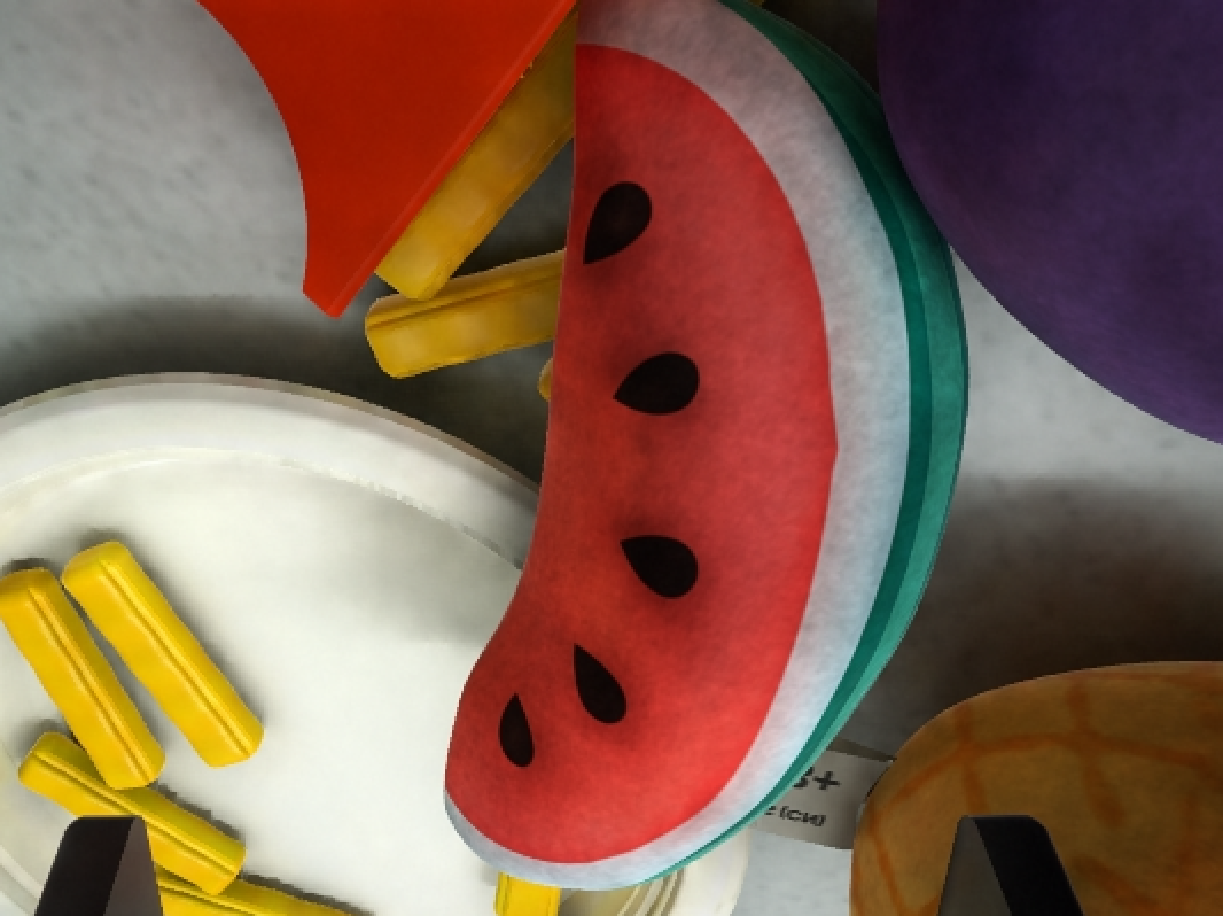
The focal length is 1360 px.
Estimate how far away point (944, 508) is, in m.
0.179
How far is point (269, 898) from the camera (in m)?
0.298
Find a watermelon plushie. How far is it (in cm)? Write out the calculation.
Position in the image: (698, 414)
Endpoints: (656, 878), (805, 32)
Span in the image = √((805 - 656)² + (878 - 32)²) = 859 px
True span ≈ 11.6 cm
Distance from the camera = focal length · true span / span in the image = 1360 · 11.6 / 859 = 18.4 cm
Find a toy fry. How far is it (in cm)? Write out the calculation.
Position in the image: (63, 627)
Endpoints: (50, 697), (105, 661)
Span in the image = √((105 - 50)² + (697 - 661)²) = 66 px
True span ≈ 1.2 cm
Distance from the camera = focal length · true span / span in the image = 1360 · 1.2 / 66 = 24.7 cm
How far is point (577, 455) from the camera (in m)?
0.183
